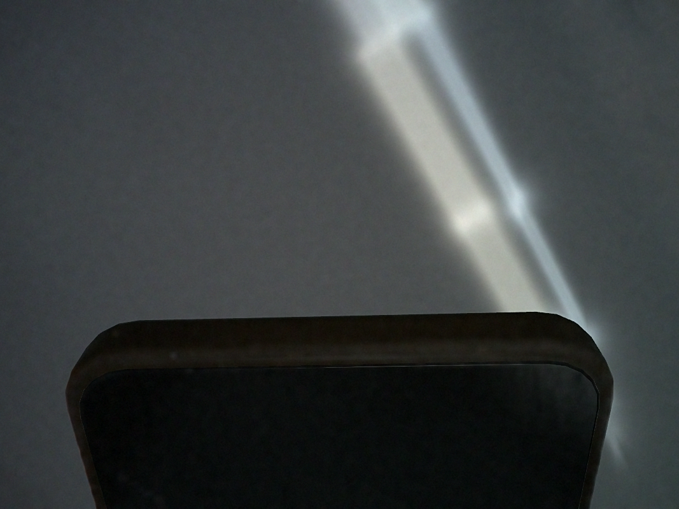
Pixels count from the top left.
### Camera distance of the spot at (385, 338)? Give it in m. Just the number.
0.083

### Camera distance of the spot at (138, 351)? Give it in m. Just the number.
0.083

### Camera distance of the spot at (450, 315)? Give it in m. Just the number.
0.087

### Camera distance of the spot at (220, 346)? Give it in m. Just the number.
0.083

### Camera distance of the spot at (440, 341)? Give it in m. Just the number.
0.082

